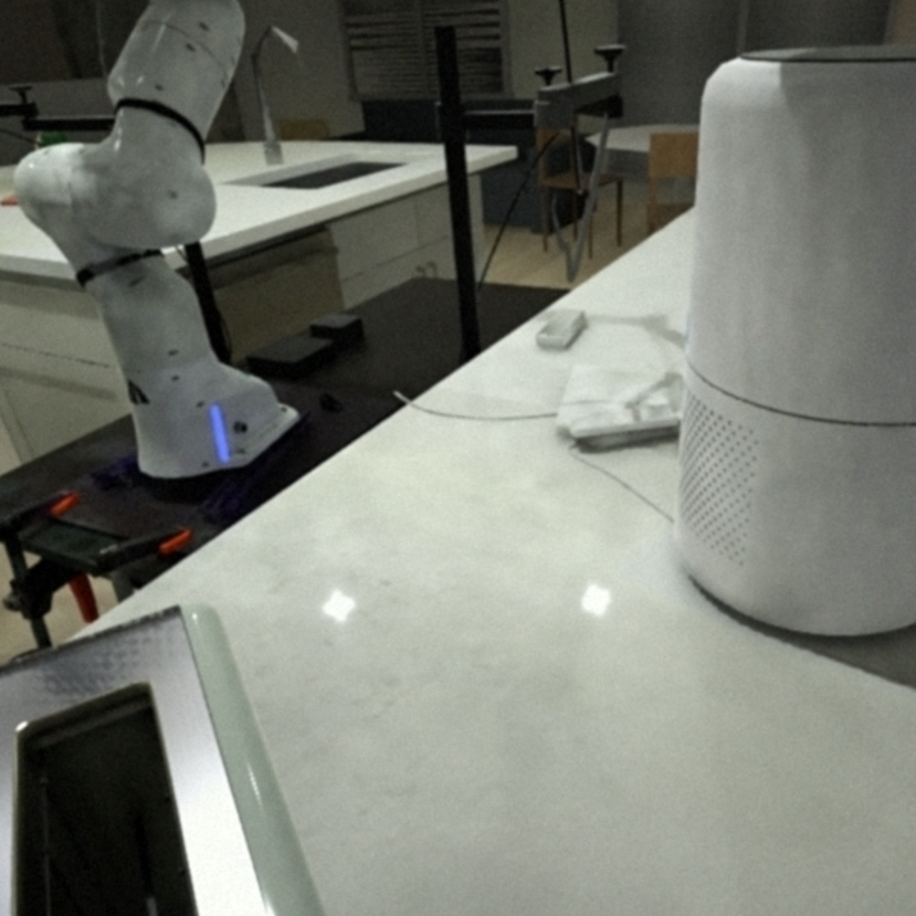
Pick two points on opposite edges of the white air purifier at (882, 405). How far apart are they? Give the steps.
Real span ~ 35.4 cm
Edges: (867, 633), (906, 44)
Apparent span = sqrt((906 - 867)**2 + (633 - 44)**2) = 590 px
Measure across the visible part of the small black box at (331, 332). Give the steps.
Real span ~ 10.3 cm
Edges: (309, 332), (363, 332)
Apparent span = 363 - 309 = 54 px
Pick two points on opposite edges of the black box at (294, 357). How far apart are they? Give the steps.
Real span ~ 14.4 cm
Edges: (250, 352), (331, 362)
Apparent span = sqrt((331 - 250)**2 + (362 - 352)**2) = 82 px
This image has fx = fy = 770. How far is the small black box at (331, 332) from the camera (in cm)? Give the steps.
Depth = focal length * real span / apparent span = 770 * 10.3 / 54 = 146.9 cm
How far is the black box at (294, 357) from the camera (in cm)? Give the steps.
Depth = focal length * real span / apparent span = 770 * 14.4 / 82 = 135.2 cm
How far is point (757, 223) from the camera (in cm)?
43.3
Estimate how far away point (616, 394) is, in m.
0.882
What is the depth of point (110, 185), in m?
0.805
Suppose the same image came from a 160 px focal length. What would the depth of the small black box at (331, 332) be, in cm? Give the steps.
Depth = focal length * real span / apparent span = 160 * 10.3 / 54 = 30.5 cm
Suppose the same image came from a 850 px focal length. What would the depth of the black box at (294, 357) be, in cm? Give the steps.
Depth = focal length * real span / apparent span = 850 * 14.4 / 82 = 149.3 cm
